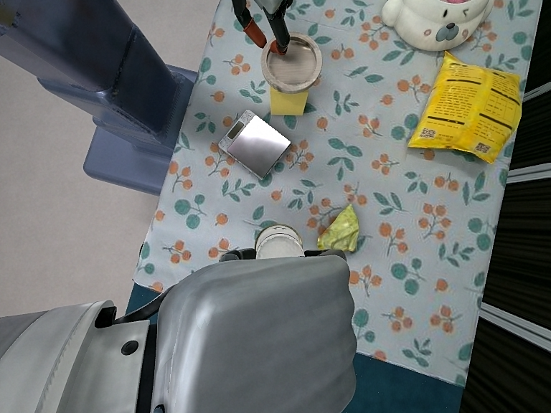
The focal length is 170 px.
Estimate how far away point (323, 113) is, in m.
0.37
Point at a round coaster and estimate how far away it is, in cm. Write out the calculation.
Location: (306, 65)
Opposite edges: (262, 71), (321, 54)
Span in pixels = √((321 − 262)² + (71 − 54)²) = 61 px
True span ≈ 10.3 cm
Distance = focal length × true span / span in pixels = 170 × 10.3 / 61 = 28.7 cm
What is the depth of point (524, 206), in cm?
57.6
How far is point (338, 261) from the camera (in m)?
0.10
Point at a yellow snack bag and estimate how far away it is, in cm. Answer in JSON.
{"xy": [476, 105], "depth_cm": 32.9}
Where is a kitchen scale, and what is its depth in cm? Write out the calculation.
Location: (245, 135)
Opposite edges: (232, 126), (277, 162)
Span in pixels = √((277 − 232)² + (162 − 126)²) = 58 px
True span ≈ 12.6 cm
Distance = focal length × true span / span in pixels = 170 × 12.6 / 58 = 36.9 cm
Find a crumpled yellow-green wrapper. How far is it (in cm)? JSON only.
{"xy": [338, 239], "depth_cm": 32.8}
